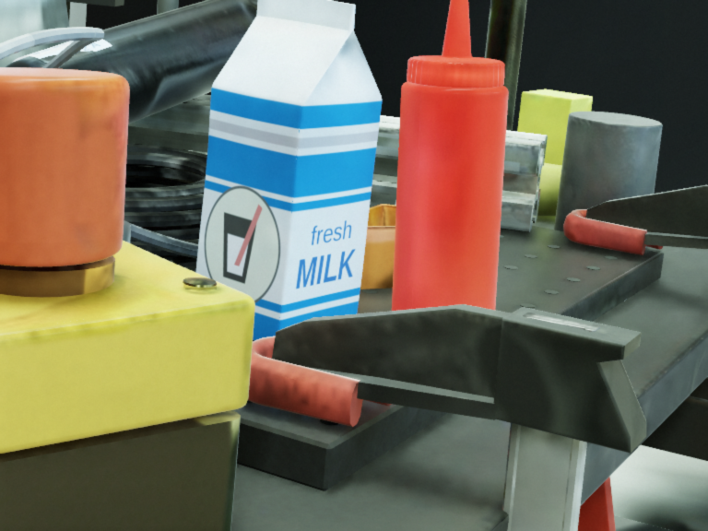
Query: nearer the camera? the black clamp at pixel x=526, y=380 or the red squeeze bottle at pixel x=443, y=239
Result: the black clamp
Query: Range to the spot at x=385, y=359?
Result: about 36cm
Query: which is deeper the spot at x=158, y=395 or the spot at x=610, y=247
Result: the spot at x=610, y=247
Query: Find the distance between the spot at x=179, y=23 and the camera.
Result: about 61cm
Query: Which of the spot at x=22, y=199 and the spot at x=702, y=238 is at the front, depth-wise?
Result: the spot at x=22, y=199
